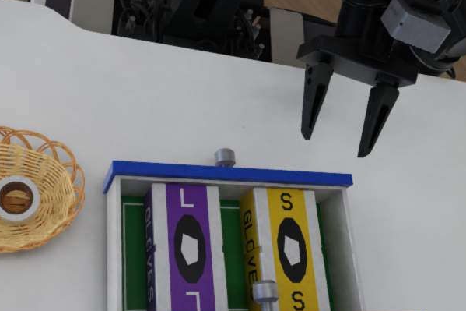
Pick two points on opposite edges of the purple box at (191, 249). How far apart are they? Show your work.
Physical size ≈ 7.6 cm
Endpoints: (144, 251), (222, 249)
Apparent size = √((222 - 144)² + (251 - 249)²) = 78 px
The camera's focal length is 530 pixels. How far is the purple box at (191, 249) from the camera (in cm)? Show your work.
Distance from the camera = focal length × physical size / apparent size = 530 × 7.6 / 78 = 51.6 cm
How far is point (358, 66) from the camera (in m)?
0.508
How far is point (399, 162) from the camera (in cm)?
67.7
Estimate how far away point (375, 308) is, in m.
0.598
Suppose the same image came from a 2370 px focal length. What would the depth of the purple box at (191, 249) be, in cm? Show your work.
Distance from the camera = focal length × physical size / apparent size = 2370 × 7.6 / 78 = 230.9 cm
